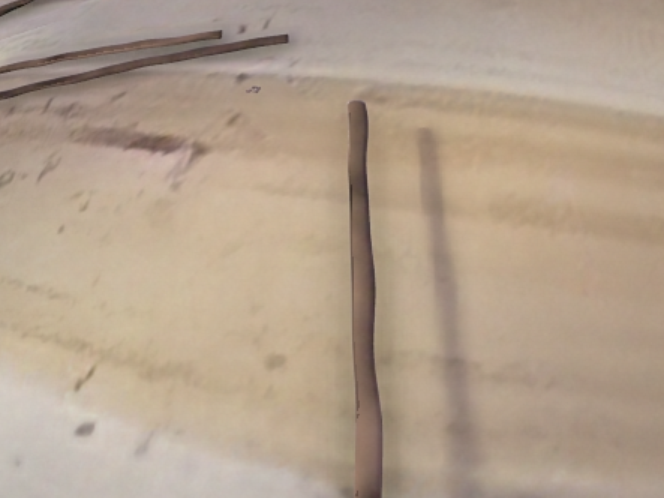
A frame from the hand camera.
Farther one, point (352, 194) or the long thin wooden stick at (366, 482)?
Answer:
Point (352, 194)
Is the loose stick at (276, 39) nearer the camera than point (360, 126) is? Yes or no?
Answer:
No
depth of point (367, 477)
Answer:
About 4.4 in
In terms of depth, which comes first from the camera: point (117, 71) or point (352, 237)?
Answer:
Point (352, 237)
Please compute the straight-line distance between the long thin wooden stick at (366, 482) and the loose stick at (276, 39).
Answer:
About 7.3 in
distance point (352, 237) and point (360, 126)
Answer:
About 1.6 in
